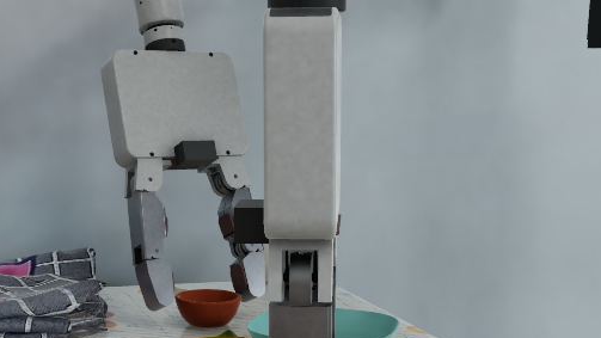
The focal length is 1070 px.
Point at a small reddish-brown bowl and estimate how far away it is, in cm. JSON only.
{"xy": [216, 306], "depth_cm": 115.7}
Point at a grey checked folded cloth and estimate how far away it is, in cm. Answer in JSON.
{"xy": [16, 296], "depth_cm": 113.6}
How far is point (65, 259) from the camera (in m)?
1.314
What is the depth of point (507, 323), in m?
1.730
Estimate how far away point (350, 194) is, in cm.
160.9
